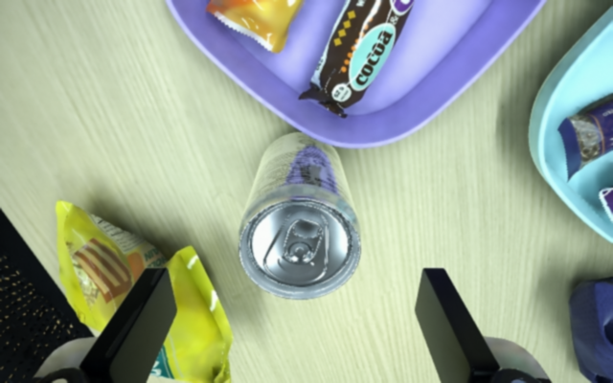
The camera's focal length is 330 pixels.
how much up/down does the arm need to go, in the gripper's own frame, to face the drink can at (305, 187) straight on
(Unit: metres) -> Up 0.022 m.
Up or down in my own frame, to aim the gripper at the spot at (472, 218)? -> Down.
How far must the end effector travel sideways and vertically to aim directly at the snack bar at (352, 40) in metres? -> Right 0.029 m, then up 0.076 m.
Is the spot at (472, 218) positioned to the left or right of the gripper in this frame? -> Right.
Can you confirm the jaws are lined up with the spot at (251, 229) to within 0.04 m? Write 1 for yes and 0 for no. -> 1
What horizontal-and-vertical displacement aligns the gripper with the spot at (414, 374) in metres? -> Right 0.115 m, then down 0.236 m.
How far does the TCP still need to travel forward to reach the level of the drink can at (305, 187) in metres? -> 0.025 m.
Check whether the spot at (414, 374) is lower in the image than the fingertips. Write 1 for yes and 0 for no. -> 1.
